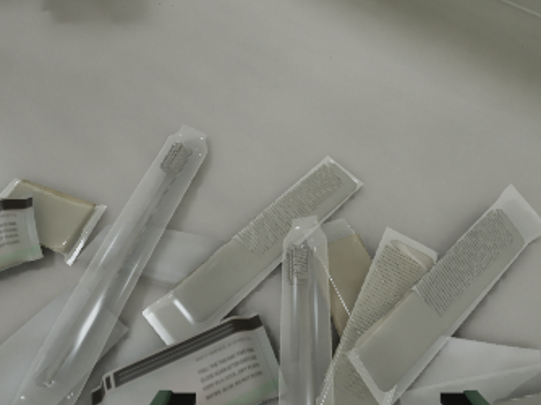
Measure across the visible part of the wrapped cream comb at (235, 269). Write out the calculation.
Actual size ≈ 15.7 cm
Endpoints: (158, 334), (351, 173)
Size in the image = sqrt((351 - 158)^2 + (334 - 173)^2) = 251 px
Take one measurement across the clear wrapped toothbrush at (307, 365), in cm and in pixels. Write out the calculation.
Actual size ≈ 2.6 cm
Endpoints: (280, 365), (331, 365)
Size in the image = 331 - 280 = 51 px
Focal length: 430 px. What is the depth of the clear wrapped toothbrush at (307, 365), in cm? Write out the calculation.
Depth = focal length * actual size / size in the image = 430 * 2.6 / 51 = 21.9 cm
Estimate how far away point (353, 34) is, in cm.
39.7
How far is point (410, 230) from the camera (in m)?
0.28
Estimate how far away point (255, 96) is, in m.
0.35
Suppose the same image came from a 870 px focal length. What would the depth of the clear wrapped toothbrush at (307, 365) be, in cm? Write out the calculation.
Depth = focal length * actual size / size in the image = 870 * 2.6 / 51 = 44.4 cm
